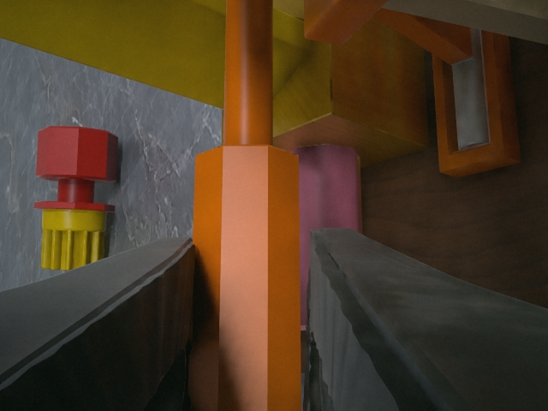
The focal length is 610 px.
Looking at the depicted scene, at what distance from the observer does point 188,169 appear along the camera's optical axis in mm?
237

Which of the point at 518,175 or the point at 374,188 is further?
the point at 374,188

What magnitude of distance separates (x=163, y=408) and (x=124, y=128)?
23.9cm

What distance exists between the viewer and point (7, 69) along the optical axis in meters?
0.461

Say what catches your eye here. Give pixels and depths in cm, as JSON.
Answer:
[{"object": "orange octagonal rod", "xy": [241, 319], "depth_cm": 6.3}, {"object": "red octagonal knob", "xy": [59, 149], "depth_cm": 26.1}]

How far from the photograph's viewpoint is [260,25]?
7.5cm

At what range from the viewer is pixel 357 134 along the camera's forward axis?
12.3cm

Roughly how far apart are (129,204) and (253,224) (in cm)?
21.5

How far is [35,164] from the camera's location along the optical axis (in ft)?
1.236

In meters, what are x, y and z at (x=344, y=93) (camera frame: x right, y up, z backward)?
(0.013, 0.021, -0.116)

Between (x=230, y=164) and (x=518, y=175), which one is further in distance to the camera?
(x=518, y=175)

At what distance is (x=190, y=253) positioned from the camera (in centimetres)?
6.4

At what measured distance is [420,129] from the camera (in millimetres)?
130

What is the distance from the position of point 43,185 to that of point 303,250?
276 mm

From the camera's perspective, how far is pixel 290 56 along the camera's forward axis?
12.0 cm

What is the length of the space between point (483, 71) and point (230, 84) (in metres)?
0.065

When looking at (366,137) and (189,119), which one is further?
(189,119)

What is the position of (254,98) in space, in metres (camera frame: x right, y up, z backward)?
(-0.002, 0.013, -0.072)
